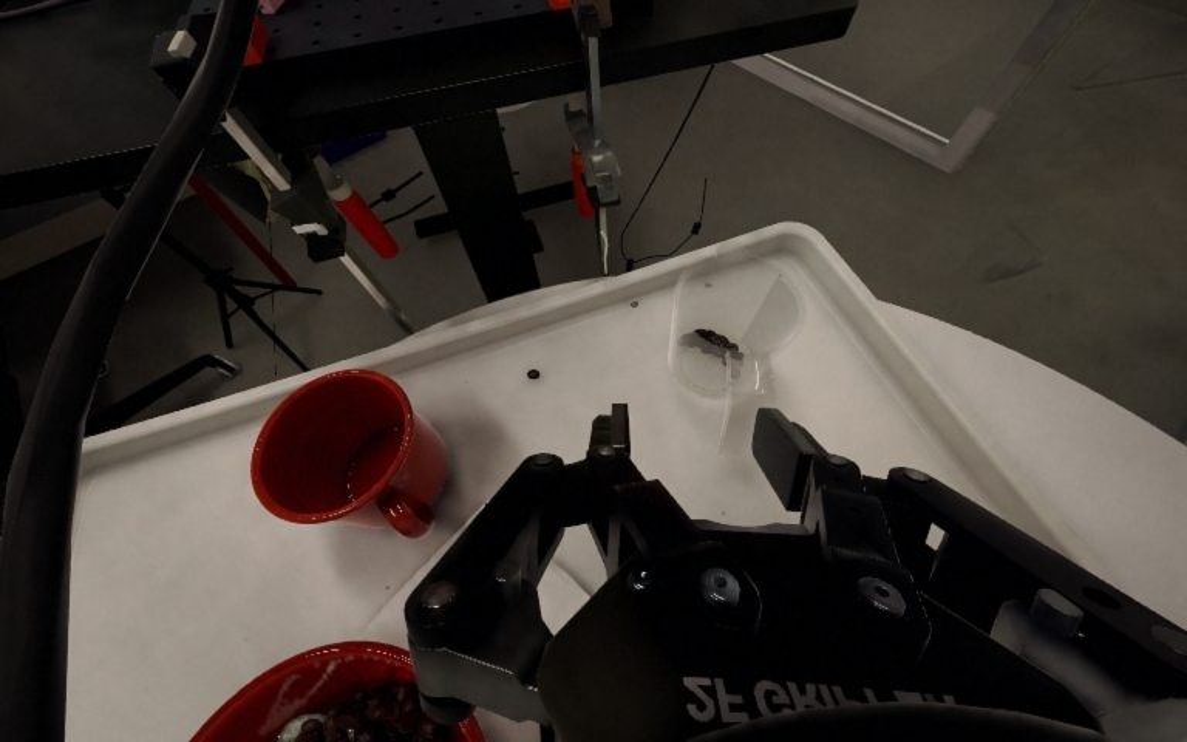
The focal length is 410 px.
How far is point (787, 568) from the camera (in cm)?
8.4
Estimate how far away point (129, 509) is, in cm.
30.4
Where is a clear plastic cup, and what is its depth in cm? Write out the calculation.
Location: (764, 299)
Edge pixels: (670, 327), (771, 364)
Size in pixels = √((771 - 670)² + (364 - 327)²) = 108 px
Real size ≈ 7.1 cm
Depth = focal length × real size / size in pixels = 410 × 7.1 / 108 = 27.0 cm
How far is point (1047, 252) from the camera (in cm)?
128.6
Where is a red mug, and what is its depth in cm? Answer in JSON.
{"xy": [328, 433], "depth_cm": 28.3}
